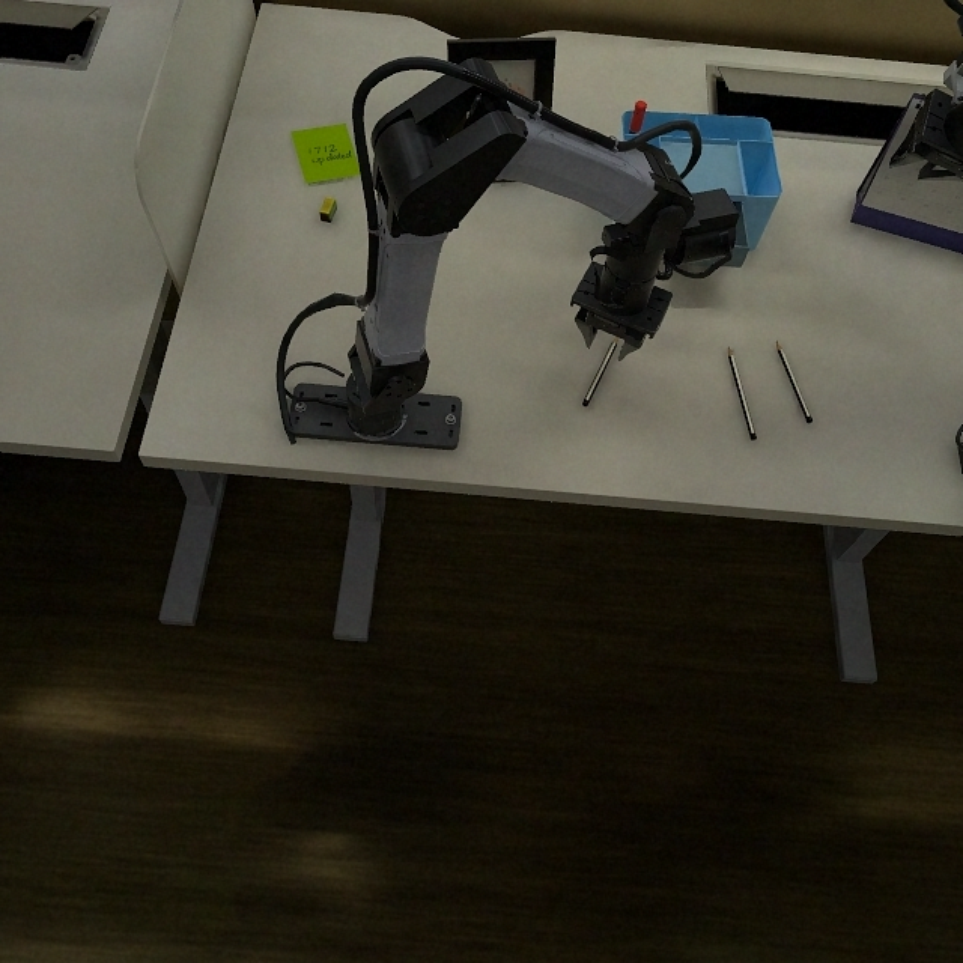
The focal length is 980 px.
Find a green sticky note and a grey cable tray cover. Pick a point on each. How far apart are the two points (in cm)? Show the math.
Green sticky note: at (315, 163), depth ≈ 133.8 cm
Grey cable tray cover: at (846, 92), depth ≈ 142.5 cm
Offset across the image ≈ 77.3 cm
Depth offset = 142.5 - 133.8 = 8.7 cm
Straight-line distance = sqrt(offset across the image^2 + depth offset^2) = sqrt(77.3^2 + 8.7^2) = 77.8 cm
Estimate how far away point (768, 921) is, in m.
1.796
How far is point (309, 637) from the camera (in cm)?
200.7
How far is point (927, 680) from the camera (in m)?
2.034
